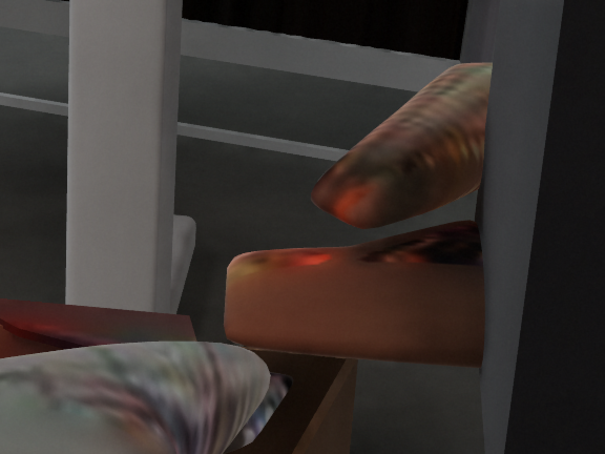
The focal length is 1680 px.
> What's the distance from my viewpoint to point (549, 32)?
11.6 in.
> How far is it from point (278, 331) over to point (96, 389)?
2.7 in.
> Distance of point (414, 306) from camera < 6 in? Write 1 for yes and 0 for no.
0
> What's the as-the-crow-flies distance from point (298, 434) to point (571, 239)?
10.4 in.
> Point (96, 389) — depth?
16.6 in.
